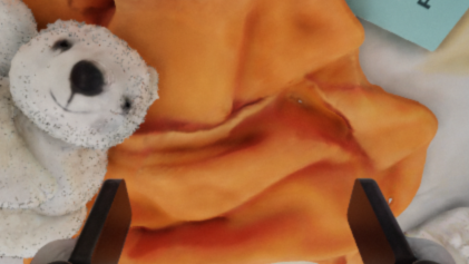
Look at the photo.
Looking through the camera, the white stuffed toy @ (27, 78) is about 6.4 inches away.
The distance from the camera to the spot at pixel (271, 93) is 10.9 inches.
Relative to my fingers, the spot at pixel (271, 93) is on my right.
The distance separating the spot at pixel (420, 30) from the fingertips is 8.8 inches.
